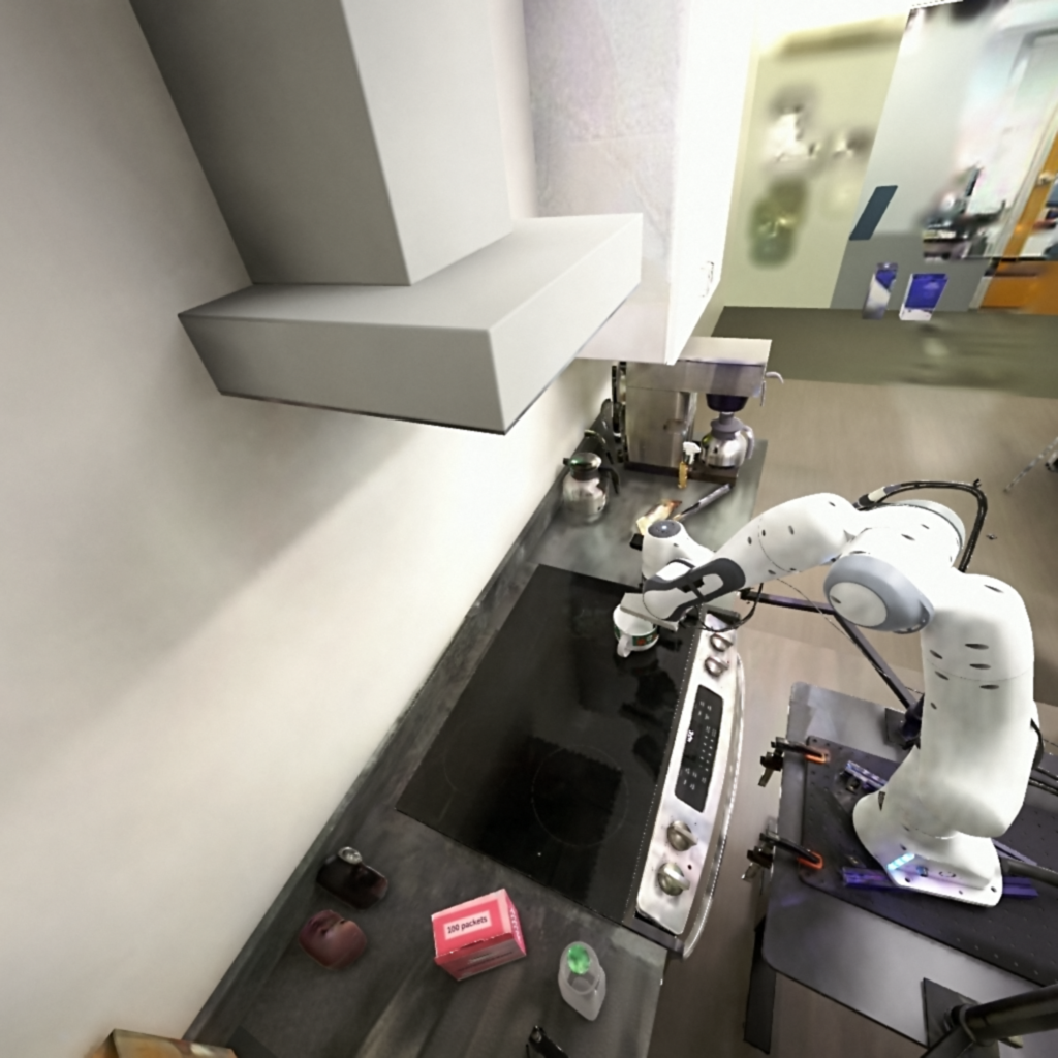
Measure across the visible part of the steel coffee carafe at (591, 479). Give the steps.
Real size ≈ 21.8 cm
Edge pixels: (591, 452), (591, 514)
Apparent size = 514 - 452 = 62 px
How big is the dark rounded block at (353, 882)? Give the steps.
Real size ≈ 12.5 cm
Edge pixels: (327, 858), (375, 903)
Apparent size = √((375 - 327)² + (903 - 858)²) = 66 px
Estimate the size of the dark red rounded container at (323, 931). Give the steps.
Real size ≈ 10.6 cm
Edge pixels: (309, 920), (355, 958)
Apparent size = √((355 - 309)² + (958 - 920)²) = 60 px
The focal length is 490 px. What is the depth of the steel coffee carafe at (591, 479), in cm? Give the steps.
Distance = focal length · real size / apparent size = 490 · 21.8 / 62 = 172.3 cm
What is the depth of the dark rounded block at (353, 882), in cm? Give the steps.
Distance = focal length · real size / apparent size = 490 · 12.5 / 66 = 92.8 cm
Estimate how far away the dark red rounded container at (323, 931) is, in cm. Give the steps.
Distance = focal length · real size / apparent size = 490 · 10.6 / 60 = 86.6 cm
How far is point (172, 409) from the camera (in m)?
0.583
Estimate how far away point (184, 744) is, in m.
0.679
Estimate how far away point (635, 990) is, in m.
0.822
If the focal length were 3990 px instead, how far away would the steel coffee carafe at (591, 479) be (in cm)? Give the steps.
Distance = focal length · real size / apparent size = 3990 · 21.8 / 62 = 1402.9 cm
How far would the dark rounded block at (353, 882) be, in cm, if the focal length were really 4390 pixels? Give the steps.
Distance = focal length · real size / apparent size = 4390 · 12.5 / 66 = 831.4 cm
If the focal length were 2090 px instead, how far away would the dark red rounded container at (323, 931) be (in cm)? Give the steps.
Distance = focal length · real size / apparent size = 2090 · 10.6 / 60 = 369.2 cm
